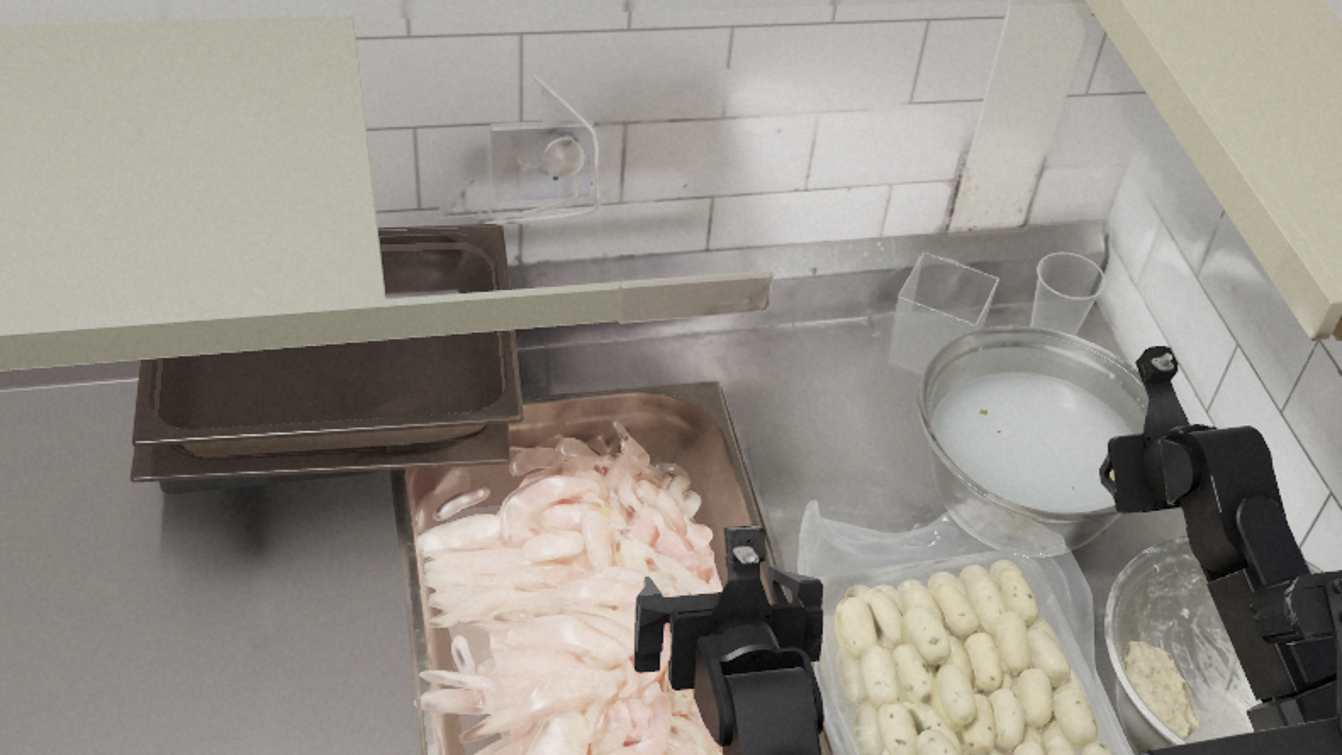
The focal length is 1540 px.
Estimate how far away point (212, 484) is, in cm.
147.5
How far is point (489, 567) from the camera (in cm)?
136.8
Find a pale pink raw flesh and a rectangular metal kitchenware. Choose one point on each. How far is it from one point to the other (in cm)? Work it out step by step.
Pale pink raw flesh: pixel (564, 738), depth ~ 120.8 cm
Rectangular metal kitchenware: pixel (153, 467), depth ~ 135.5 cm
Offset across the image ~ 43.7 cm
Depth offset = 135.5 - 120.8 = 14.7 cm
Straight-line distance = sqrt(offset across the image**2 + depth offset**2) = sqrt(43.7**2 + 14.7**2) = 46.1 cm
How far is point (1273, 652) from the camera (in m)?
1.186
